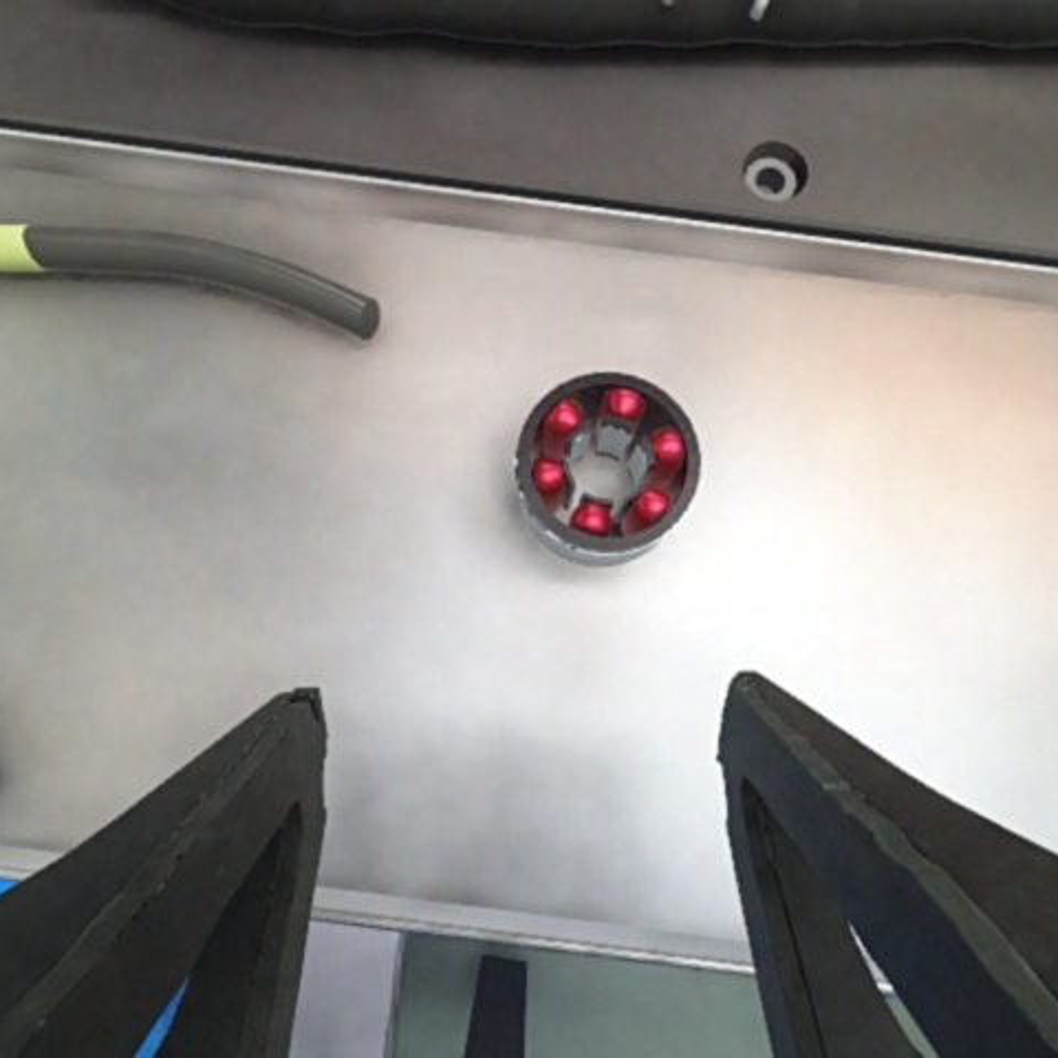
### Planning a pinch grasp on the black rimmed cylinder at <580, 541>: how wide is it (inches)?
approx. 1.4 inches

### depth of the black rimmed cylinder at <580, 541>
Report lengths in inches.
approx. 5.3 inches

